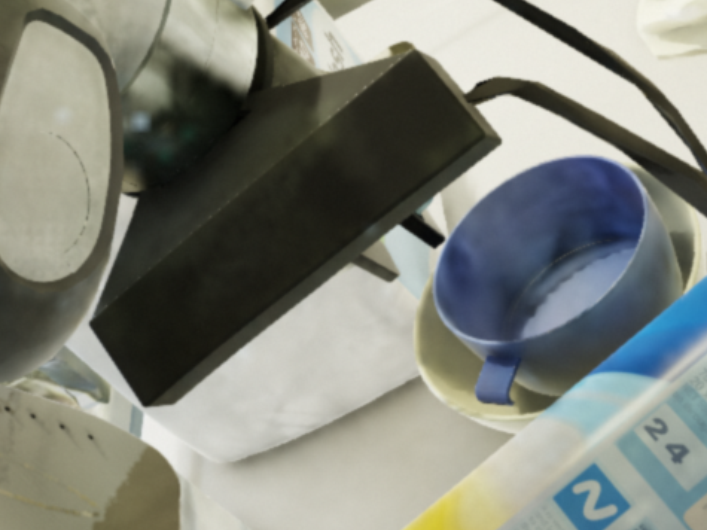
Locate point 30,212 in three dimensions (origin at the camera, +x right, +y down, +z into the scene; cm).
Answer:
(-8.2, -1.3, 37.6)

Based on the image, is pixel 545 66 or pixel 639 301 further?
pixel 545 66

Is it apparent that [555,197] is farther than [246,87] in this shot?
Yes

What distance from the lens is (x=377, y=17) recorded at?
990 millimetres

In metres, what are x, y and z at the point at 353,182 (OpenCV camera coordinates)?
(0.000, -0.025, 0.457)

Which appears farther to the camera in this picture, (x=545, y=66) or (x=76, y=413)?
(x=545, y=66)

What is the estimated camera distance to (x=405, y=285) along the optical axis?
72.5 centimetres

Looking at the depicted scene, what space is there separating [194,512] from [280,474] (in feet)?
0.23

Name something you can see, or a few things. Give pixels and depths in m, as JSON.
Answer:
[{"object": "blue cup", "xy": [564, 283], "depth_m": 0.711}]

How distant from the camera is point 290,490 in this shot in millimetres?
759

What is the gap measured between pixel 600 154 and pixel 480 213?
0.11 m

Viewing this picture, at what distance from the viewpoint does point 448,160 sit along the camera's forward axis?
17.60 inches

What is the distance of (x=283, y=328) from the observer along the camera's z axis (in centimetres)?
71.1

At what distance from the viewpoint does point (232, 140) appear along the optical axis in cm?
48.4

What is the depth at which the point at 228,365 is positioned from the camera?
72.8 cm

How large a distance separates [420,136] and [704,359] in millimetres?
143

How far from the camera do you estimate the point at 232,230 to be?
47.0cm
